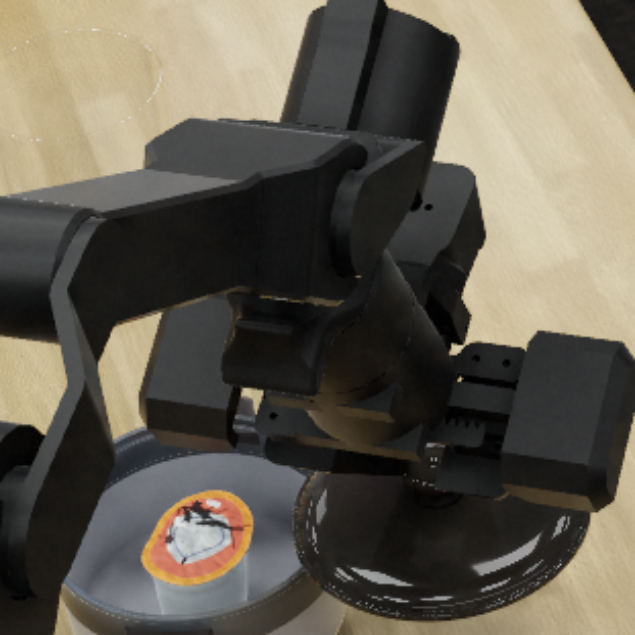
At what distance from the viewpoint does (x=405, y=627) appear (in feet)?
4.737

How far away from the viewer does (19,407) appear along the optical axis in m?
1.584

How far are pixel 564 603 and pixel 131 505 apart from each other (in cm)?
19.2

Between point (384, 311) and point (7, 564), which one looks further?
point (384, 311)

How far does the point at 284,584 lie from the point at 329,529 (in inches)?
1.32

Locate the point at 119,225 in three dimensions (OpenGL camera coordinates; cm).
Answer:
(-5.6, 2.6, -97.7)

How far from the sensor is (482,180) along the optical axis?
1671mm

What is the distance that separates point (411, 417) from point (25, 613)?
356mm

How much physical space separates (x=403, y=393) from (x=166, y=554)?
0.216m

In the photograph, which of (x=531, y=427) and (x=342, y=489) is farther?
(x=342, y=489)

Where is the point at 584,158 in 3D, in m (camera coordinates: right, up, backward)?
(0.131, 0.078, -1.674)

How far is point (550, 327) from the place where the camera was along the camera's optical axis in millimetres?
1580

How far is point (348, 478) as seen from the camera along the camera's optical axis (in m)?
1.388

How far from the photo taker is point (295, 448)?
51.91 inches

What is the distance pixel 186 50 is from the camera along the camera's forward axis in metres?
1.786

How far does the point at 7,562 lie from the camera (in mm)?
907

